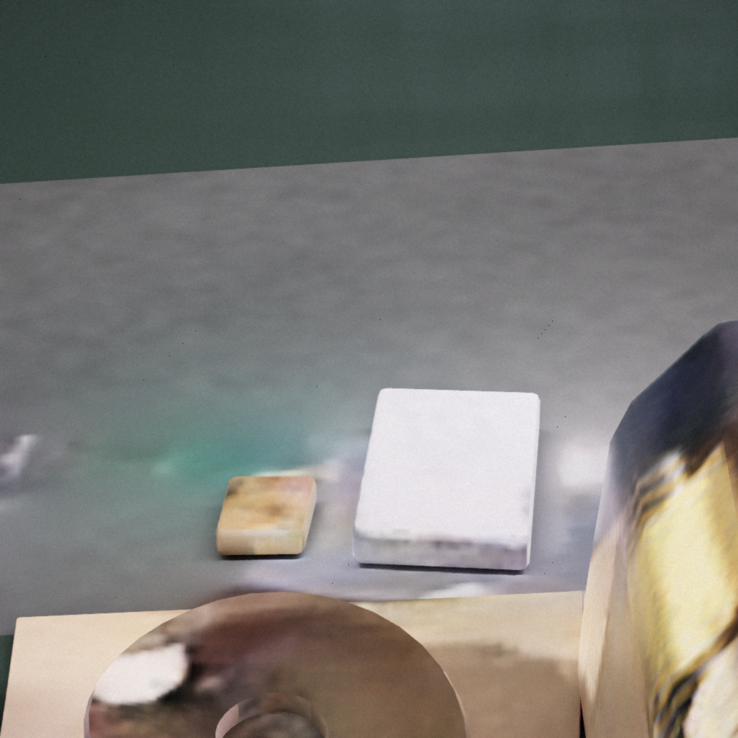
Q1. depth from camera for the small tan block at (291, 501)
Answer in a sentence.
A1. The depth is 63.1 cm.

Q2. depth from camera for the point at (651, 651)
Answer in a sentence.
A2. The depth is 47.8 cm.

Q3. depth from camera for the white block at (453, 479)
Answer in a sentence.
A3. The depth is 63.1 cm.

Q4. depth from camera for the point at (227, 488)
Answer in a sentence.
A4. The depth is 63.8 cm.

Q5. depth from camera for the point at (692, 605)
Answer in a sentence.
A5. The depth is 47.2 cm.

